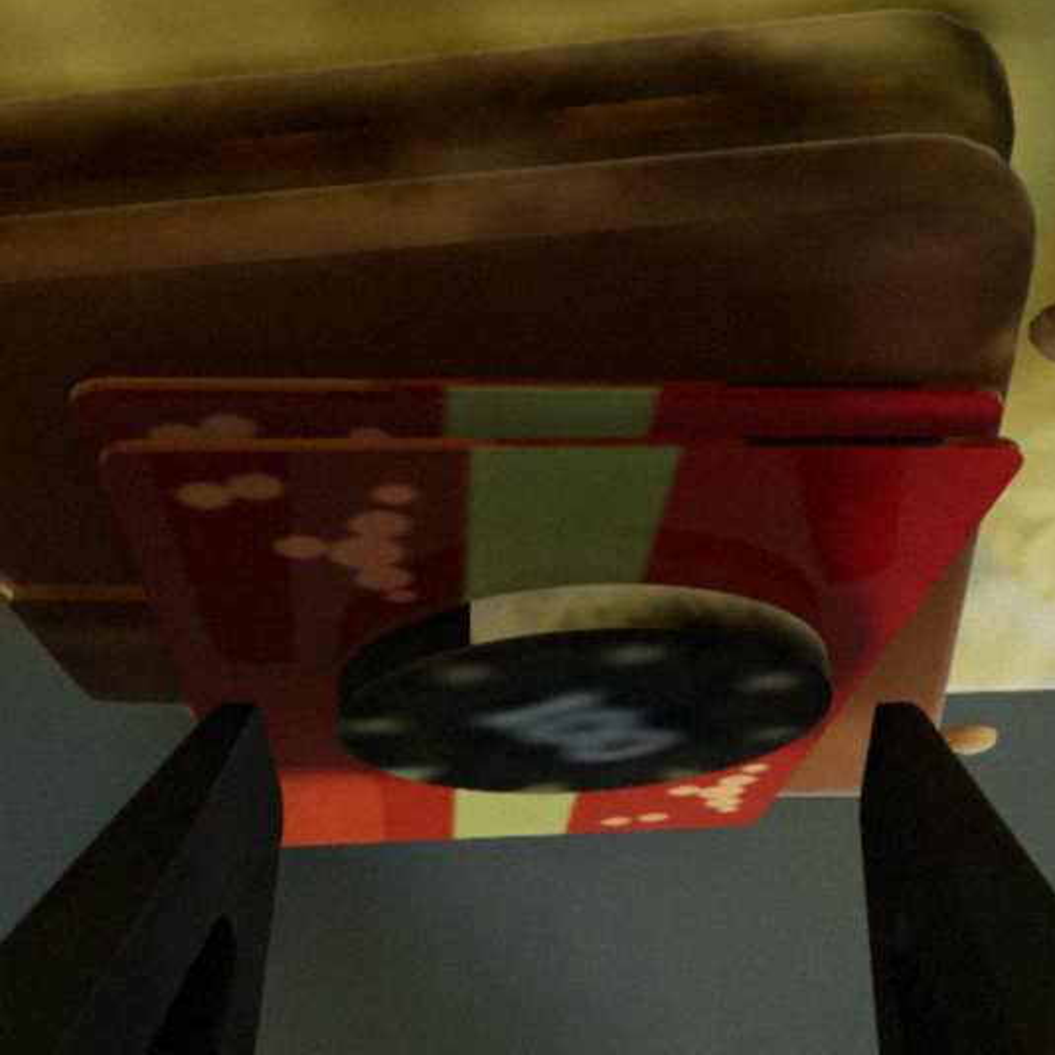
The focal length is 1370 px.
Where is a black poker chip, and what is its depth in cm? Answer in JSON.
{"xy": [554, 722], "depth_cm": 10.8}
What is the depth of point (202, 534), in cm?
8.5
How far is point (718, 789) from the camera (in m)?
0.143
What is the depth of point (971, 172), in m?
0.071
